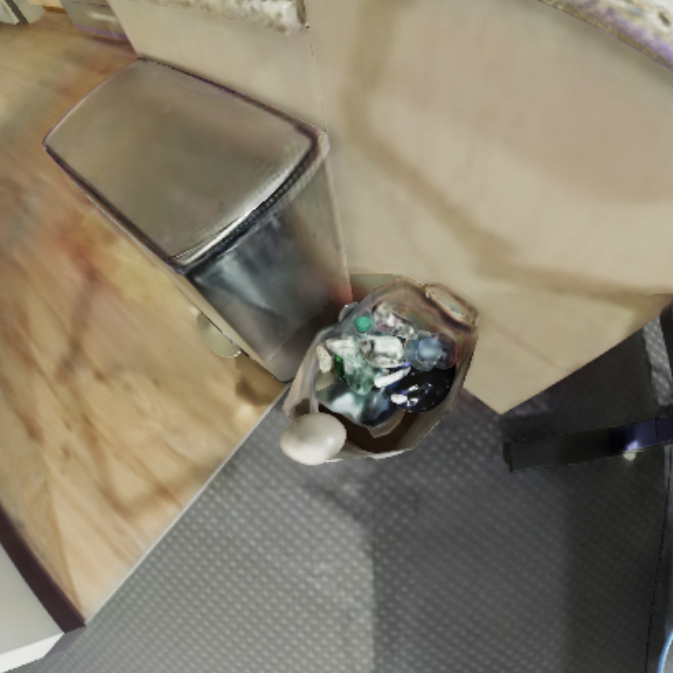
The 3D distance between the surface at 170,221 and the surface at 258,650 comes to one hundred centimetres.
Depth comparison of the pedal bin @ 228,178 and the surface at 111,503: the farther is the surface at 111,503.
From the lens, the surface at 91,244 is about one hundred thirty-two centimetres away.
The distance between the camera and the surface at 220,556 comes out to ninety-eight centimetres.
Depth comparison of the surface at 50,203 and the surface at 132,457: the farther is the surface at 50,203.
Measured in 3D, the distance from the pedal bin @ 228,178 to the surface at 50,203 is one hundred thirty-five centimetres.
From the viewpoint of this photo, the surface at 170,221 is fifty-one centimetres away.
